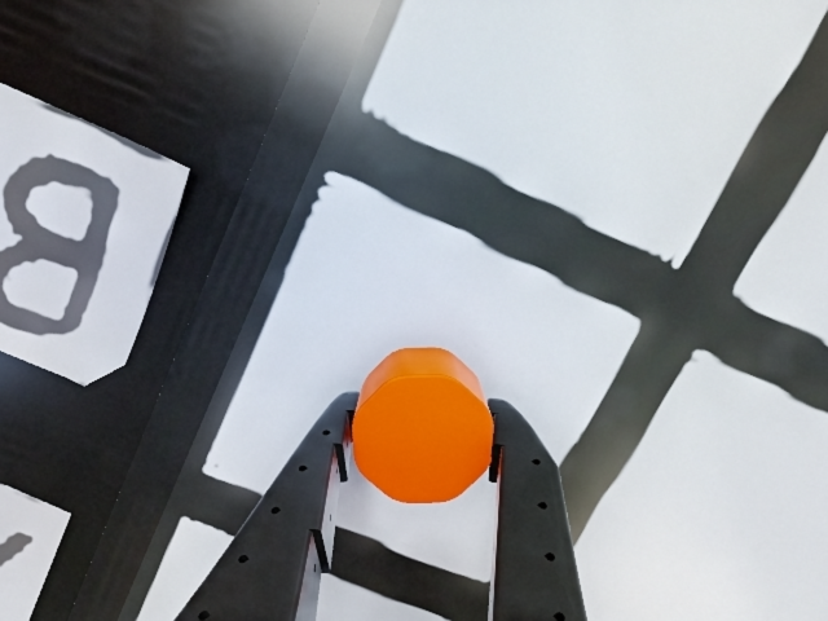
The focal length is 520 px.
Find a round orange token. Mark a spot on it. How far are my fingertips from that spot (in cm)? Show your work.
Where the fingertips would meet: pixel (416, 397), depth ≈ 12.9 cm
Round orange token: pixel (404, 434), depth ≈ 11.2 cm
Forward = object depth - fingertip depth = 11.2 - 12.9 = -1.7 cm
Right of the fingertips ≈ -0.3 cm
Down from the fingertips ≈ 0.5 cm
Distance = √(forward² + right² + down²) = √((-1.7)² + (-0.3)² + 0.5²) = 1.8 cm
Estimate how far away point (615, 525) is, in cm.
14.1
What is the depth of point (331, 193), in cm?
12.2
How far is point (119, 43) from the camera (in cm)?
11.5
